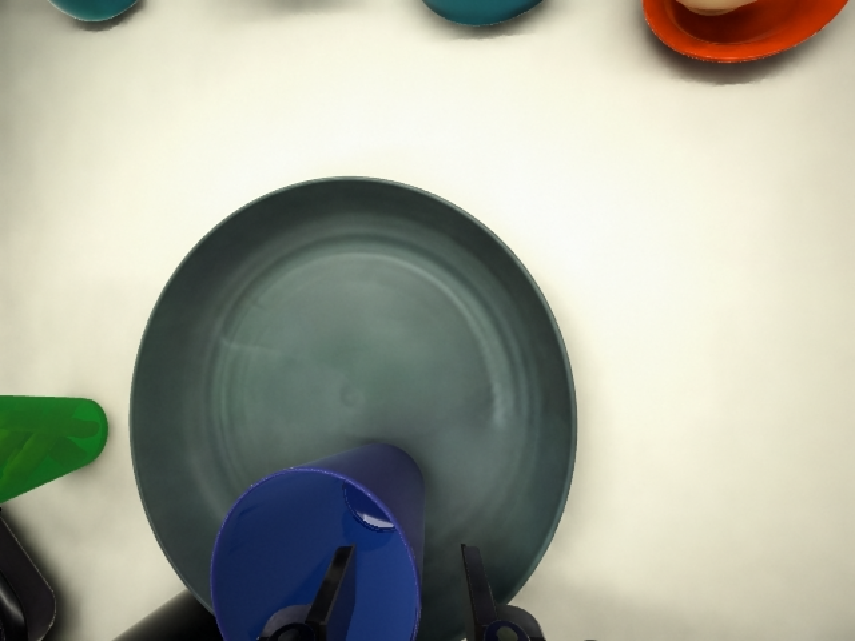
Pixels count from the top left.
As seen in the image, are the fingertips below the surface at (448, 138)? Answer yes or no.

yes

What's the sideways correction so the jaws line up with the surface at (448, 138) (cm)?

right by 2.1

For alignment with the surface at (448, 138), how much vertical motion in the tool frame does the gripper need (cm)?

up by 22.1

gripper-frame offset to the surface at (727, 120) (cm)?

right by 17.3; up by 21.1; forward by 3.4

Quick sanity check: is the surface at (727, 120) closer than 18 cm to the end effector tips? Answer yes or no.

no

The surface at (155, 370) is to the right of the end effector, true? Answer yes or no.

no

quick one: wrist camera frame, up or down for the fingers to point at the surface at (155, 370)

up

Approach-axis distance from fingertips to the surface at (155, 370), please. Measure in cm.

6.9

